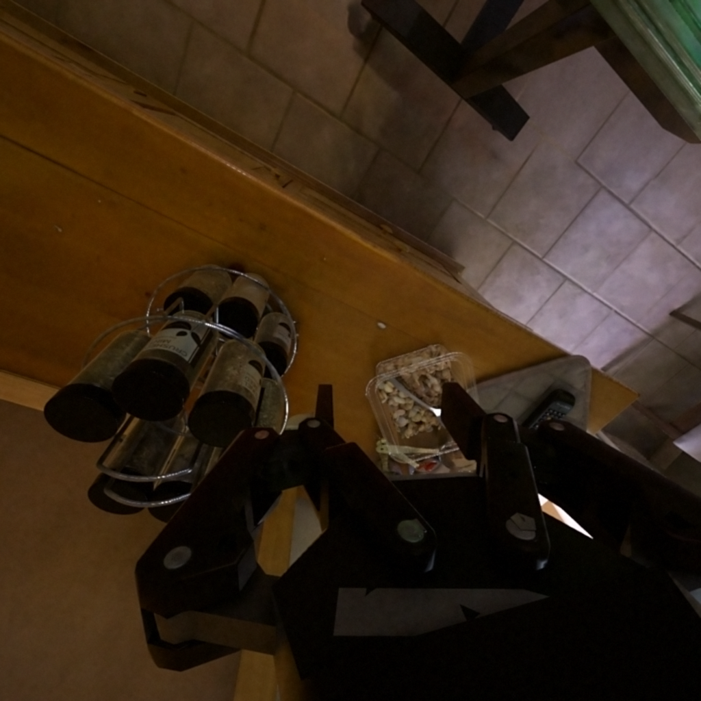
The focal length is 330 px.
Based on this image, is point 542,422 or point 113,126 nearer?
point 542,422

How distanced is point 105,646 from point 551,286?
1643 mm

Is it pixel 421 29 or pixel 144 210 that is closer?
pixel 144 210

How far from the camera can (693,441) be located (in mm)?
1259

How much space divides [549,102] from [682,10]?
2.740 ft

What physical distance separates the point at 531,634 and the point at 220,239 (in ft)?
1.408

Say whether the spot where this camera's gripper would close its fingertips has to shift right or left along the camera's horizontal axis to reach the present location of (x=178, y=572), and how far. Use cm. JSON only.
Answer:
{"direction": "left", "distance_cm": 5.2}

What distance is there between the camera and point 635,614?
3.6 cm

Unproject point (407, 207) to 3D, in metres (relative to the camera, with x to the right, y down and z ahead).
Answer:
(0.209, -0.522, 1.209)

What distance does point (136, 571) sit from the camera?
6.6cm

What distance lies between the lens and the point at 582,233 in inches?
51.39

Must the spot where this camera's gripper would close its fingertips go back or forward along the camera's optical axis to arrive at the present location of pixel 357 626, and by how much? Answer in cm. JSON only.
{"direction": "back", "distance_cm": 11.5}

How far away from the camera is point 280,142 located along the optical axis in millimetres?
1079

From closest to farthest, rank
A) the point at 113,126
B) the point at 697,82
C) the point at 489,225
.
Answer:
1. the point at 113,126
2. the point at 697,82
3. the point at 489,225

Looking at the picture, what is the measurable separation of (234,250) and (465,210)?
42.51 inches

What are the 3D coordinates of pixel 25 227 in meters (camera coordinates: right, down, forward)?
(-0.366, -0.139, 0.373)

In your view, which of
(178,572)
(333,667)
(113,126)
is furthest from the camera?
(113,126)

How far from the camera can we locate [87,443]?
1.473 feet

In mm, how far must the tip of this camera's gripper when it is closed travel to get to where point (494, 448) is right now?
77

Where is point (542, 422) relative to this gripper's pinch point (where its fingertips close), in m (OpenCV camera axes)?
(0.054, 0.003, -0.049)

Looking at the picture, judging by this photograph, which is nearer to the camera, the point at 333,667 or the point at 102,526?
the point at 333,667

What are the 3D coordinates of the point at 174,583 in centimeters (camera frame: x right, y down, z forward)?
(-3.4, 4.5, 6.4)

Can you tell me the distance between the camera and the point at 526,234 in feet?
4.236

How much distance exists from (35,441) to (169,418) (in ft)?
1.125

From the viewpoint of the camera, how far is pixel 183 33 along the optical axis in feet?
3.058

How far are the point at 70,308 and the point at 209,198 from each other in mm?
239

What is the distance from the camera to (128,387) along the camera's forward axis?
212 millimetres
